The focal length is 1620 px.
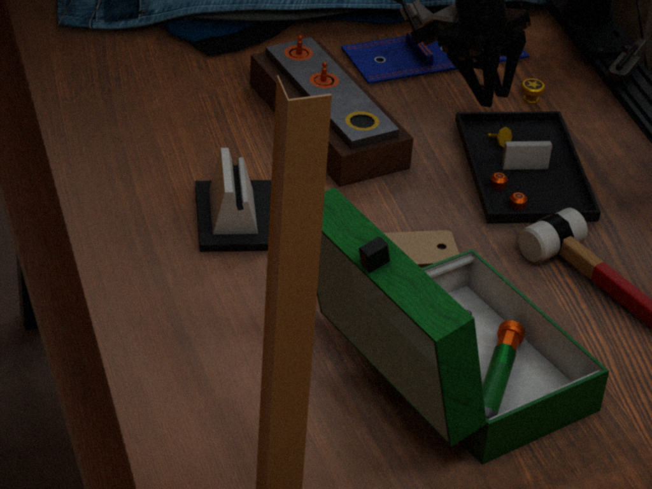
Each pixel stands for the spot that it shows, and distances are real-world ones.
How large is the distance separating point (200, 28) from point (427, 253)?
1.729 feet

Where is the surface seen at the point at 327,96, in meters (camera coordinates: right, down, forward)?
(0.001, -0.071, 0.774)

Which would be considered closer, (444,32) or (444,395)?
(444,395)

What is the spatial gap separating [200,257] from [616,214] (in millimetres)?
489

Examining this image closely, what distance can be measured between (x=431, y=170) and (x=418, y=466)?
49.1 cm

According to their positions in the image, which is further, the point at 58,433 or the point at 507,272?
the point at 58,433

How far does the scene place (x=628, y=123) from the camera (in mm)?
2037

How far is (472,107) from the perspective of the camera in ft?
6.705

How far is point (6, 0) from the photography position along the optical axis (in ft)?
7.156

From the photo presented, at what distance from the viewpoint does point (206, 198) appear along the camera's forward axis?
1.840 m

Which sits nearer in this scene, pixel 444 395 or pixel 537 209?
pixel 444 395

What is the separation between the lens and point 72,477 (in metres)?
2.507

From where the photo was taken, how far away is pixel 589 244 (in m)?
1.834

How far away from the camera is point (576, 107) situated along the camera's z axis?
205.8 centimetres

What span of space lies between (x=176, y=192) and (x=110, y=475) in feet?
1.475

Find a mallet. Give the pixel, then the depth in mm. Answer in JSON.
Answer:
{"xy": [563, 223], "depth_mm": 1789}

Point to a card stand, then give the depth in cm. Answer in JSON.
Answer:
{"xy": [226, 196], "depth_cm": 175.7}

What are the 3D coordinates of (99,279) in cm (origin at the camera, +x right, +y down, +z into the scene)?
(-24.1, 3.8, 173.1)

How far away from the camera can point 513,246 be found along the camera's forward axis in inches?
71.72
